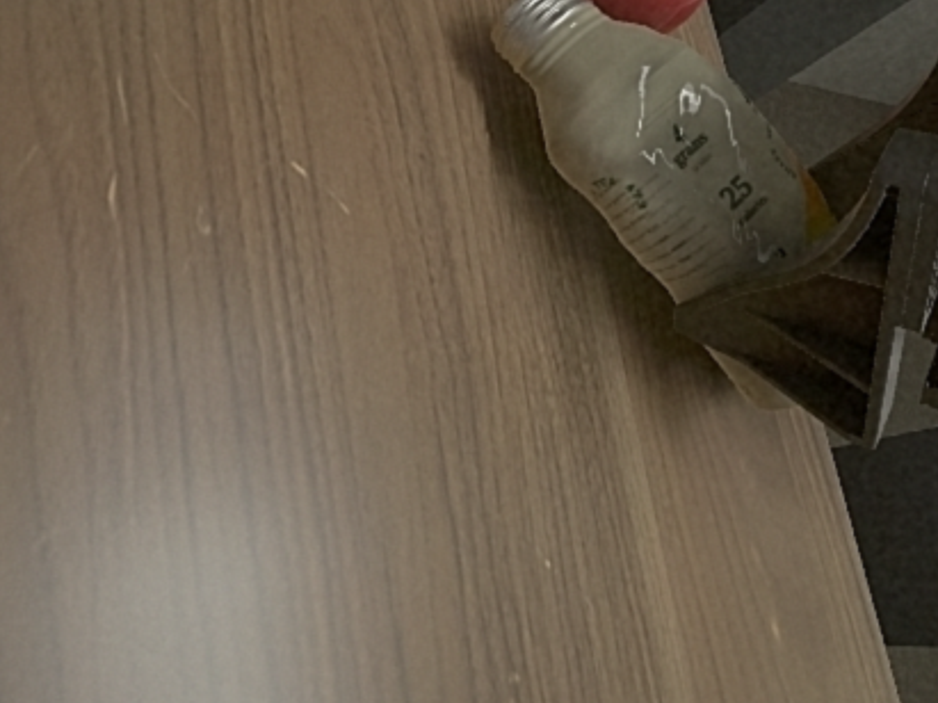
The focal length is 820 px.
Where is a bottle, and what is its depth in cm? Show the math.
Pixel: (685, 188)
Opposite edges: (584, 194), (721, 73)
Apparent size = sqrt((721 - 584)^2 + (194 - 73)^2) = 183 px
Real size ≈ 6.3 cm
Depth = focal length * real size / apparent size = 820 * 6.3 / 183 = 28.2 cm
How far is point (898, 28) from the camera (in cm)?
197.2
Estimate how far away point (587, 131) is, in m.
0.271
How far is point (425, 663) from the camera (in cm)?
22.8
